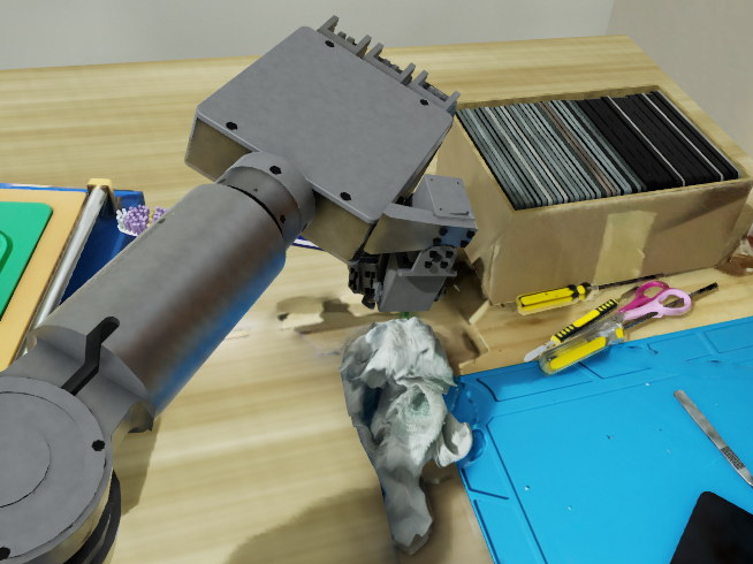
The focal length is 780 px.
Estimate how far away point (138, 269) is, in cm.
27.0
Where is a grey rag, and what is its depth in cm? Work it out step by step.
Pixel: (404, 366)
Opposite edges: (361, 444), (450, 413)
Span in pixels = √((450 − 361)² + (444 − 413)²) = 94 px
Physical span ≈ 6.6 cm
Distance from the camera = focal length × physical span / span in pixels = 780 × 6.6 / 94 = 54.8 cm
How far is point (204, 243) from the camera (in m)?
0.287
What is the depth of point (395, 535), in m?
0.511
